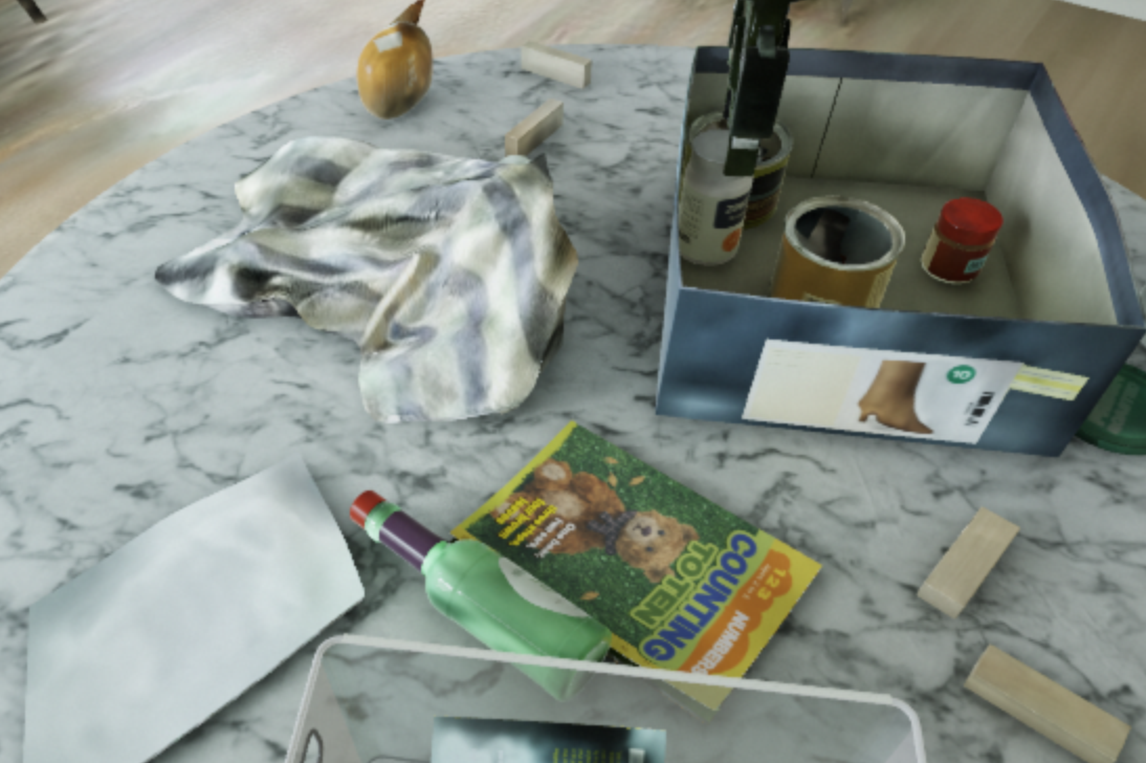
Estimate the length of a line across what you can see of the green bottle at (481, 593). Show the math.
Real size ≈ 4.6 cm
Edges: (461, 624), (505, 557)
Size in the image = sqrt((505 - 461)^2 + (624 - 557)^2) = 80 px
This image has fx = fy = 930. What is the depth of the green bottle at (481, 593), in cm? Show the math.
Depth = focal length * real size / size in the image = 930 * 4.6 / 80 = 53.5 cm
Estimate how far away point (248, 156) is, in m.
0.880
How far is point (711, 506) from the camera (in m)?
0.599
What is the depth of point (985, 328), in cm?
54.8
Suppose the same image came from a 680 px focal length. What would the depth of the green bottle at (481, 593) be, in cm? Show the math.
Depth = focal length * real size / size in the image = 680 * 4.6 / 80 = 39.1 cm
